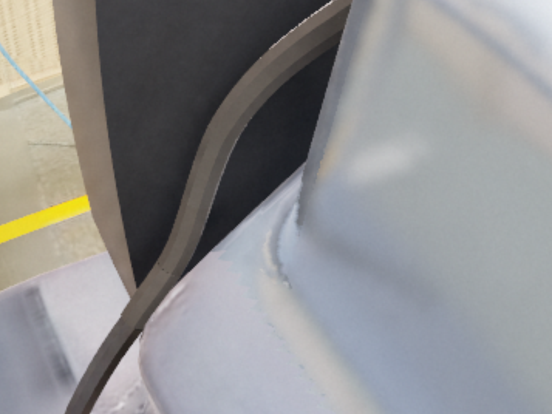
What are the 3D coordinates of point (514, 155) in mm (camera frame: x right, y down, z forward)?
(49, -11, 90)

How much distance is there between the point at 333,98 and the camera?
14.2 centimetres

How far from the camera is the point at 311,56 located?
0.181 meters

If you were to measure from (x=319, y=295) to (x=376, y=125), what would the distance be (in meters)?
0.088

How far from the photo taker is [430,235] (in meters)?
0.122

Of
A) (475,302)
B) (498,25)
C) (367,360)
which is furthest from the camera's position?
(367,360)

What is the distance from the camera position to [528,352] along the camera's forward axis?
0.103 m

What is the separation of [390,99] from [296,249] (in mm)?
92

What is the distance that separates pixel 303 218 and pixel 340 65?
6.5 centimetres

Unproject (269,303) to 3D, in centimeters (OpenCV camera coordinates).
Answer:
(-0.3, 4.5, 22.1)

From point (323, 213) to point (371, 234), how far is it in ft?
0.082

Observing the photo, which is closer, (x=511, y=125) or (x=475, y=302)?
(x=511, y=125)

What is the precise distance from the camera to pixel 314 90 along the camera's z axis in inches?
11.10

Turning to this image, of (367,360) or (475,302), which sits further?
(367,360)

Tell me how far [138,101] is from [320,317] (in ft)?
0.421

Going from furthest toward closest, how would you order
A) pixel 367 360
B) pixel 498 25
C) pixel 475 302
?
pixel 367 360
pixel 475 302
pixel 498 25

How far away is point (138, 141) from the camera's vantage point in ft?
0.770

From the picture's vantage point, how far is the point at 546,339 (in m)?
0.097

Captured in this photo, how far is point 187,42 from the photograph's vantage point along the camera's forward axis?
20.6cm

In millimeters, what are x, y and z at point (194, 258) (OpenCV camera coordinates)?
(-61, 38, 351)

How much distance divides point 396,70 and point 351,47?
0.062ft

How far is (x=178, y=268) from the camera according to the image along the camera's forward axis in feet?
0.800
